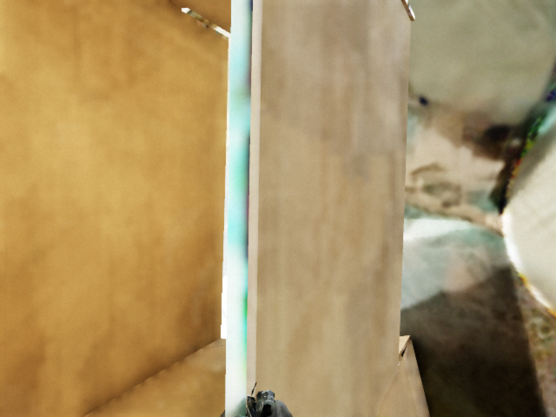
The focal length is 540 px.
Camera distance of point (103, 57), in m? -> About 0.30 m.
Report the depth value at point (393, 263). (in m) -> About 0.35 m.
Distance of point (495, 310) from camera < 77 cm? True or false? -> True.
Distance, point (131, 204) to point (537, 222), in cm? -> About 40 cm.
